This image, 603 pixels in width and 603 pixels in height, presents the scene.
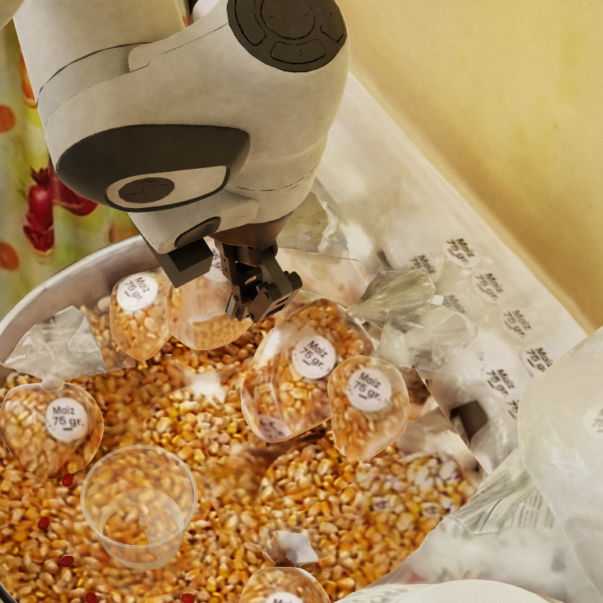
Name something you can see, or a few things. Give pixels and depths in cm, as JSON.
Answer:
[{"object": "filled kernel bag", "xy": [60, 419], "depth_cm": 138.7}, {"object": "clear plastic cup", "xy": [169, 506], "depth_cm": 139.6}]

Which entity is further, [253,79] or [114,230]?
[114,230]

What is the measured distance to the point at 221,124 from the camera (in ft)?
3.764

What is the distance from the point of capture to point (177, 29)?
1173mm

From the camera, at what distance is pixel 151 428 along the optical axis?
1450mm

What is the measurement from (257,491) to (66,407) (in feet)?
0.491

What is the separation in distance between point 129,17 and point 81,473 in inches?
15.19

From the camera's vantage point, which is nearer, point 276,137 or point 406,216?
point 276,137

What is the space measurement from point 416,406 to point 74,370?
0.252 meters

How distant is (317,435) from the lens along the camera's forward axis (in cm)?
145.8

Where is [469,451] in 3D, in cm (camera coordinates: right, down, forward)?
(12.0, 10.7, 145.8)

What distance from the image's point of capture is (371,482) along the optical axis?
1.440m

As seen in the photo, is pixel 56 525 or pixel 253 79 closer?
pixel 253 79

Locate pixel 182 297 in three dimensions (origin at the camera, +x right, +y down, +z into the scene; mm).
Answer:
(-83, -3, 1419)

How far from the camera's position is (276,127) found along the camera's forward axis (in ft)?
3.813

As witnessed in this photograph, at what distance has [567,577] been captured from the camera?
1.222 m

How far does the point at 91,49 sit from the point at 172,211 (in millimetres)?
135

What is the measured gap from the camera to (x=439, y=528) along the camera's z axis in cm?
127.9
